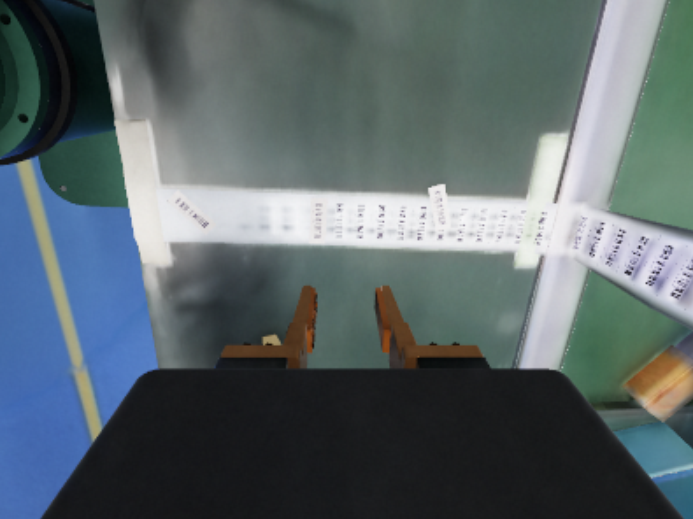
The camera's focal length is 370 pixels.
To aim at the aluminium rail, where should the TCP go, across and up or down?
Shift it 17.3 centimeters right and 6.8 centimeters up.
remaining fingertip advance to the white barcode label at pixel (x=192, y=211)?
Estimated 6.5 centimeters.
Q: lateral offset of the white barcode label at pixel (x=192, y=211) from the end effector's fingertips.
10.0 centimeters left, roughly.
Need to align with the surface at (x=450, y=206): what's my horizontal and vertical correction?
That's 7.5 centimeters right and 2.2 centimeters up.
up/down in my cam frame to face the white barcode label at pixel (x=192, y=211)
Should be up.
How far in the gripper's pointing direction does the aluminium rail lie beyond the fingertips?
The aluminium rail: 8.3 centimeters.
